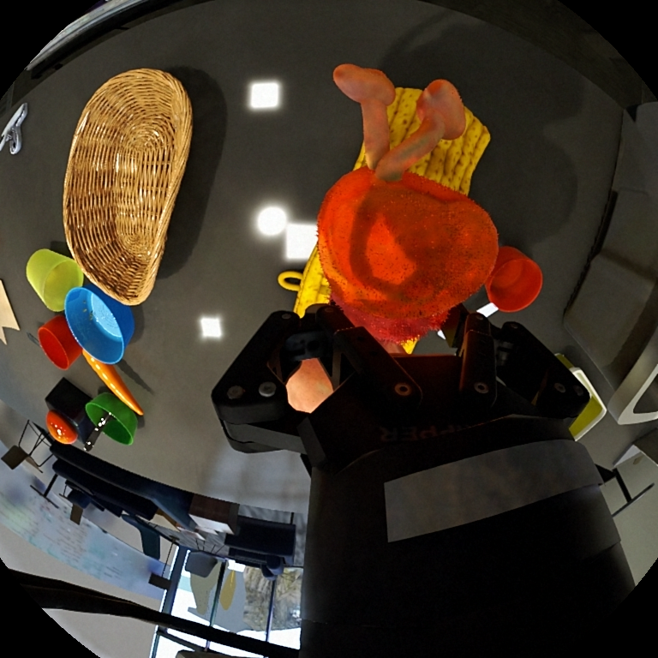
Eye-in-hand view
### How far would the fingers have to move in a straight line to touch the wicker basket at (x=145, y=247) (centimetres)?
27.0

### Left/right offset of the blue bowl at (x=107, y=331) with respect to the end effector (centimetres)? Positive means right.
-38.4

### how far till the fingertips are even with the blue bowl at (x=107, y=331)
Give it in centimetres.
10.3

